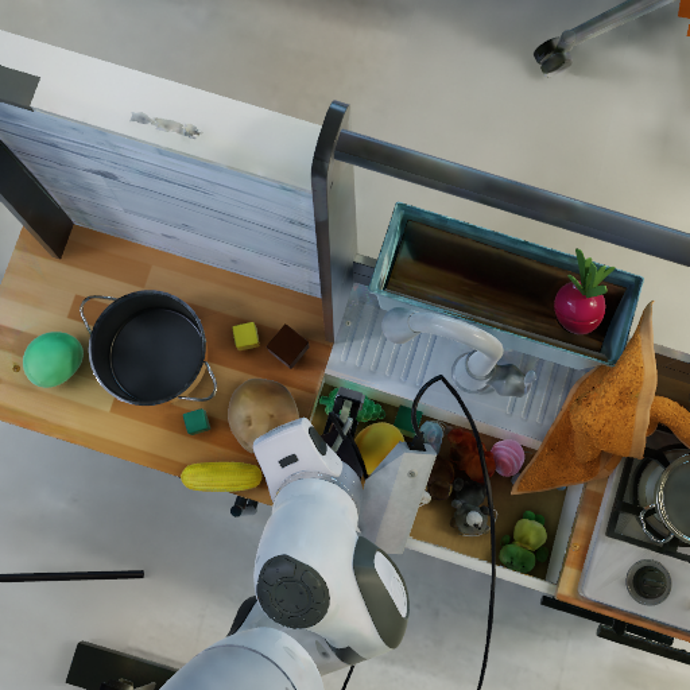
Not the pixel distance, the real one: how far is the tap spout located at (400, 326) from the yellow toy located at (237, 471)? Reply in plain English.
I'd say 26 cm.
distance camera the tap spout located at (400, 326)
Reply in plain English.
I'd estimate 96 cm.
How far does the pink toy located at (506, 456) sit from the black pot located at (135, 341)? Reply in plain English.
Best guess: 46 cm.
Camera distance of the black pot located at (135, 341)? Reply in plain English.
Depth: 113 cm.
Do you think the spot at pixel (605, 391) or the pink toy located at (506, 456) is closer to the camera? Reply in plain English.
The spot at pixel (605, 391) is nearer.
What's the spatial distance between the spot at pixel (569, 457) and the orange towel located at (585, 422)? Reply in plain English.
They're about 17 cm apart.
